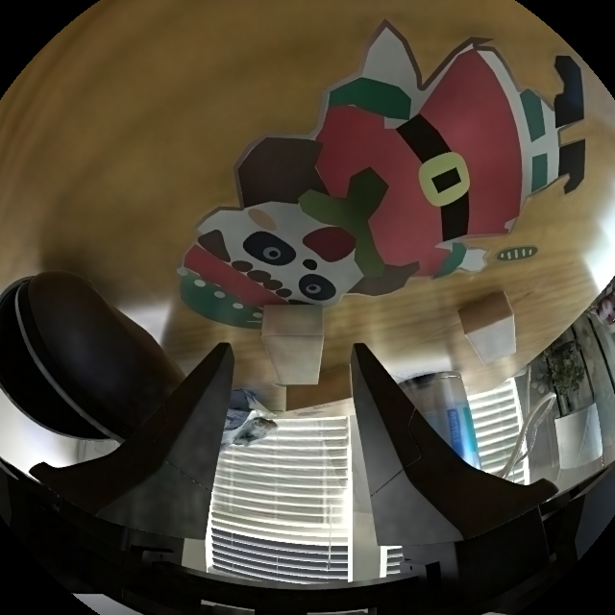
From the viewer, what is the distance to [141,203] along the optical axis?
0.06m

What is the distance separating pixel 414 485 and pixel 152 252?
0.10 metres

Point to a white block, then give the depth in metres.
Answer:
[494, 343], 0.115 metres

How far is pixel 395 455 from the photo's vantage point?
5.2 cm

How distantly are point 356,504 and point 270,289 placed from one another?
4.597 feet

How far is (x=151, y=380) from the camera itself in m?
0.09

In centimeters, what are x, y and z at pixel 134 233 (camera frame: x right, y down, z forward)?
(-5.7, -2.4, 6.8)

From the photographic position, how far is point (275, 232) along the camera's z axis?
72mm

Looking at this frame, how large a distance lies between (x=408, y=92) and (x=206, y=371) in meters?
0.09

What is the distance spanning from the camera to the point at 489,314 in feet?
0.32

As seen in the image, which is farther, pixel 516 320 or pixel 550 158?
pixel 516 320

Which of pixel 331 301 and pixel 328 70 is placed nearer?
pixel 328 70

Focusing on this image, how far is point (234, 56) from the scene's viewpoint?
0.100 feet

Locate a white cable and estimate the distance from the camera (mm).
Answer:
[512, 456], 100 mm

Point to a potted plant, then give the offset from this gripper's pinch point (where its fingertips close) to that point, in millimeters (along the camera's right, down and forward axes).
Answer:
(564,365), offset (1404, 299, 764)

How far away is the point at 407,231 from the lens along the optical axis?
0.232 ft

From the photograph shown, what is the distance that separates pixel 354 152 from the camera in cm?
5.0

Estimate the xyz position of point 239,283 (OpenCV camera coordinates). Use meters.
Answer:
(-0.025, -0.009, 0.093)

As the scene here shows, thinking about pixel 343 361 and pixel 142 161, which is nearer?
pixel 142 161

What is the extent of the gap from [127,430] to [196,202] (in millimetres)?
91
